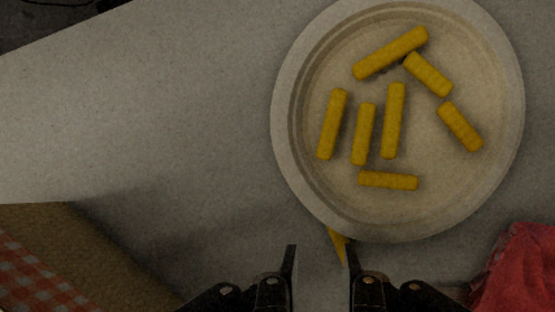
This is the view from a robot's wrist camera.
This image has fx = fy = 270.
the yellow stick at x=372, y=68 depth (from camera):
18.0 centimeters.
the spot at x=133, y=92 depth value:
22.3 centimeters.
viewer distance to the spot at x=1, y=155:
24.6 centimeters.
